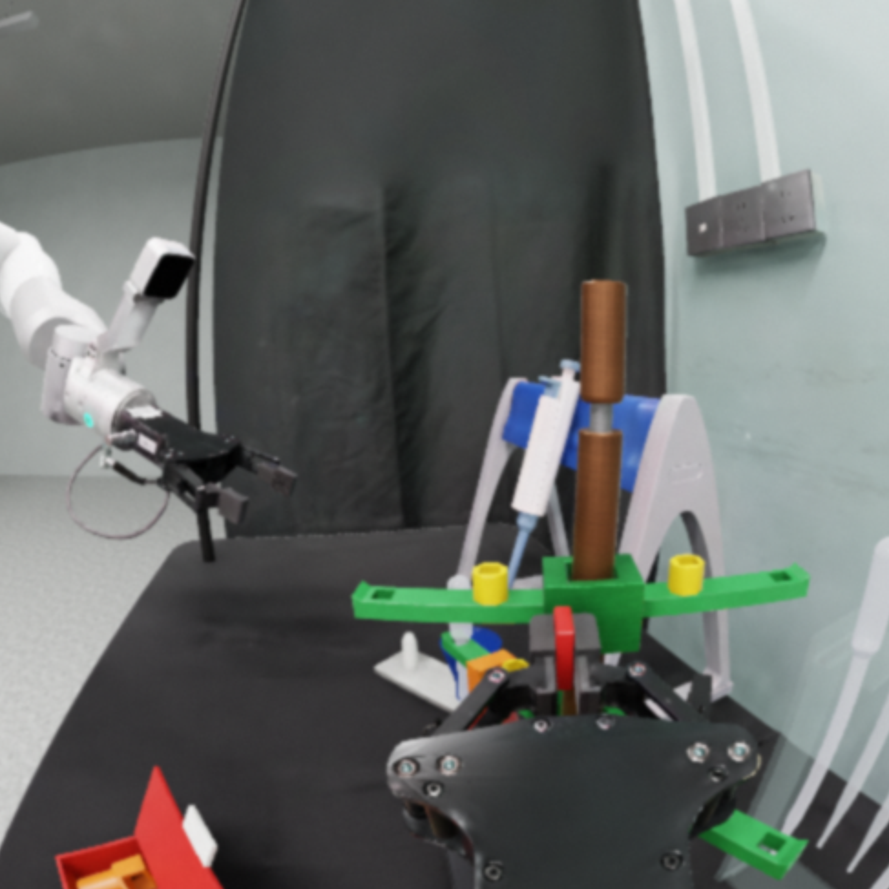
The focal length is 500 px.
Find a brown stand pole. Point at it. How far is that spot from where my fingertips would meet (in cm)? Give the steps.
Where the fingertips would meet: pixel (562, 631), depth ≈ 16.1 cm
Brown stand pole: pixel (610, 355), depth ≈ 16.4 cm
Forward = object depth − fingertip depth = 16.4 − 16.1 = 0.3 cm
Right of the fingertips ≈ 1.5 cm
Down from the fingertips ≈ -9.5 cm
Straight-line distance = √(forward² + right² + down²) = √(0.3² + 1.5² + (-9.5)²) = 9.6 cm
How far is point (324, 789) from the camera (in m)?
0.269
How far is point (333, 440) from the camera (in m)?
0.768
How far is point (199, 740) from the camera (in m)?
0.289
